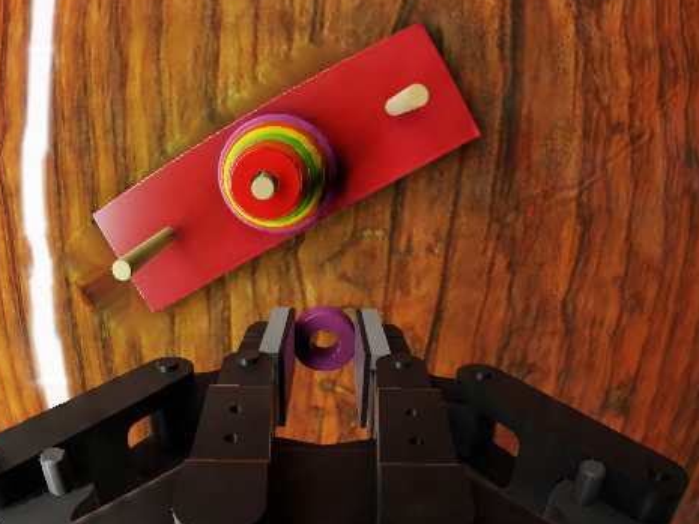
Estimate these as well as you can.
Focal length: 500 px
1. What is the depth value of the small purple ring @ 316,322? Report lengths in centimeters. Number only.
15.1
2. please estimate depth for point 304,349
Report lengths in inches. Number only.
6.0
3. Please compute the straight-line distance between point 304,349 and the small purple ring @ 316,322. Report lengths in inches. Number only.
0.4
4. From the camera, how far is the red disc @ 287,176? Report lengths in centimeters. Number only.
16.7
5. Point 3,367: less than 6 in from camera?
no
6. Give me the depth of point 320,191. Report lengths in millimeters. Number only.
194
